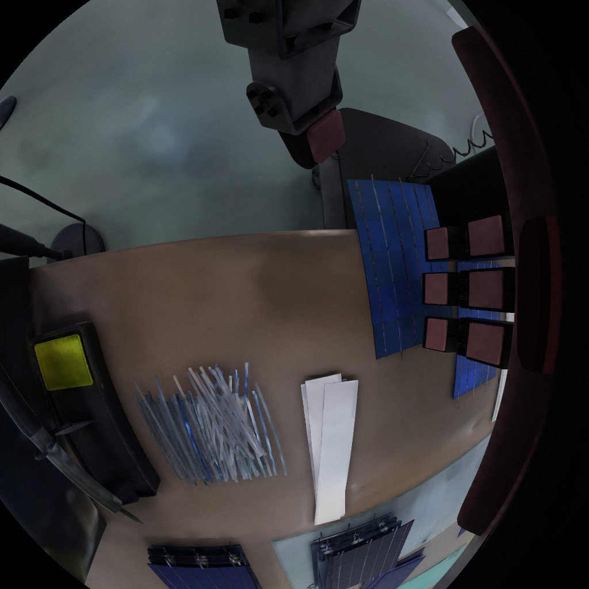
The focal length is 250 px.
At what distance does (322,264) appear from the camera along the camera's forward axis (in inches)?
7.40

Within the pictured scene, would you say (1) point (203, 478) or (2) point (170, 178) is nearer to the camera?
(1) point (203, 478)

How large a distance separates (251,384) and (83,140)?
4.471ft

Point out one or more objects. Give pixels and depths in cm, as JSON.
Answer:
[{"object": "black soldering iron stand", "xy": [98, 432], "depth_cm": 12.7}, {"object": "white strip", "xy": [333, 448], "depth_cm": 18.5}]

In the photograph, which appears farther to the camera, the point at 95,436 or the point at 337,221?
the point at 337,221

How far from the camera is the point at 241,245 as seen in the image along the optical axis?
172 mm

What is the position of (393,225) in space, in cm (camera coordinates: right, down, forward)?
(8.9, -6.2, 20.4)

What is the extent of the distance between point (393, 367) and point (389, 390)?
22 millimetres

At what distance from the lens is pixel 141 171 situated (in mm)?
794

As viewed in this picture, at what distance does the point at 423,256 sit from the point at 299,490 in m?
0.26

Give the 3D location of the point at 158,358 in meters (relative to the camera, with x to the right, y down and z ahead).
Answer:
(-0.099, 0.046, 0.156)

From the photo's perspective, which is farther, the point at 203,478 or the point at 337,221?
the point at 337,221

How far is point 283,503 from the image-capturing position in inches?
7.03

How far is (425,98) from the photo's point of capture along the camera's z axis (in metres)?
1.21

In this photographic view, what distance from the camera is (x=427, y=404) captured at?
219 mm

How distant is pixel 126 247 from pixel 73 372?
860 mm

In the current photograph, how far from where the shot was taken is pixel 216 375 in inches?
6.35

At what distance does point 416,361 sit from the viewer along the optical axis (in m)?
0.21
